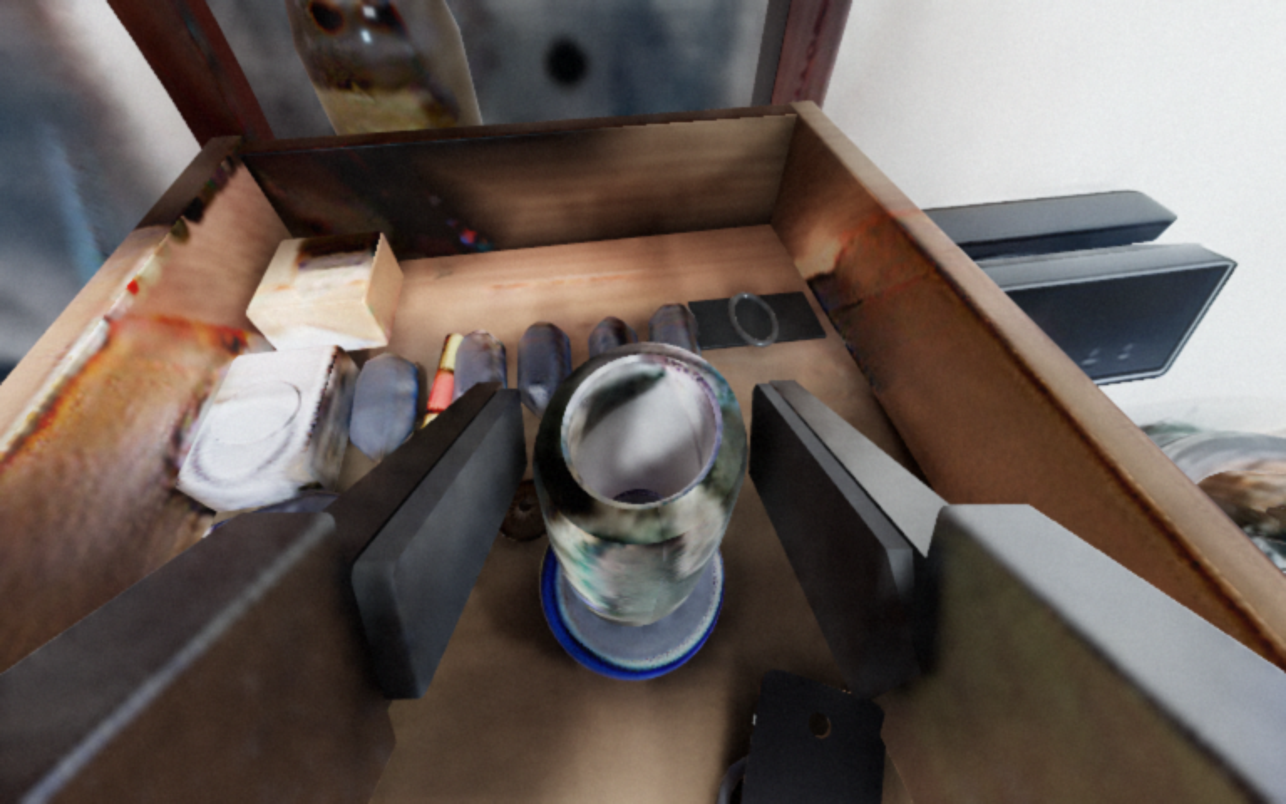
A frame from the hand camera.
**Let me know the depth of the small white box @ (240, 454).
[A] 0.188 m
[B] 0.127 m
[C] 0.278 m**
[B]

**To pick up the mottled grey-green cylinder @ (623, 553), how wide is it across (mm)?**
29 mm.

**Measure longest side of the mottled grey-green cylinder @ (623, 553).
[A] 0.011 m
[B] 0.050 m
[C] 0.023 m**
[B]

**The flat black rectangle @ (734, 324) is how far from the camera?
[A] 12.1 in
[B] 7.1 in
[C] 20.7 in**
[B]

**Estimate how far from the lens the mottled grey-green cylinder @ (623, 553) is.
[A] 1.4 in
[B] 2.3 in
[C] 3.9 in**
[B]

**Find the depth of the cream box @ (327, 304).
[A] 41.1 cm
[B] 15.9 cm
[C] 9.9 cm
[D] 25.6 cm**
[B]

